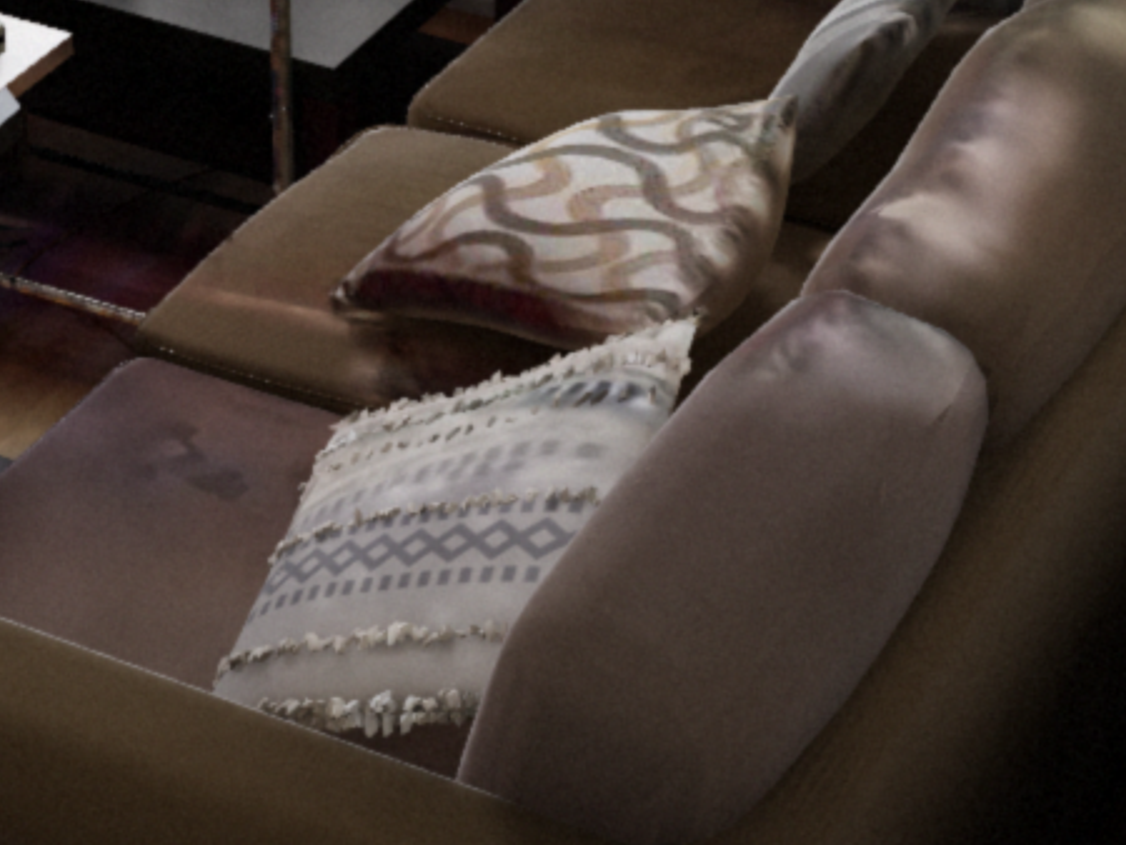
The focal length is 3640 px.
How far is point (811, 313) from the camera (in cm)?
321.1
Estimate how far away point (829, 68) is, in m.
3.917
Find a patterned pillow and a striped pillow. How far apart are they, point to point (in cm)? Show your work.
Patterned pillow: pixel (571, 273), depth ~ 363.2 cm
Striped pillow: pixel (884, 11), depth ~ 398.5 cm
Difference in the image plane ~ 44.0 cm
Depth difference = 398.5 - 363.2 = 35.3 cm
Straight-line distance = sqrt(difference in the image plane**2 + depth difference**2) = sqrt(44.0**2 + 35.3**2) = 56.4 cm
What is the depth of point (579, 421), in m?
3.267
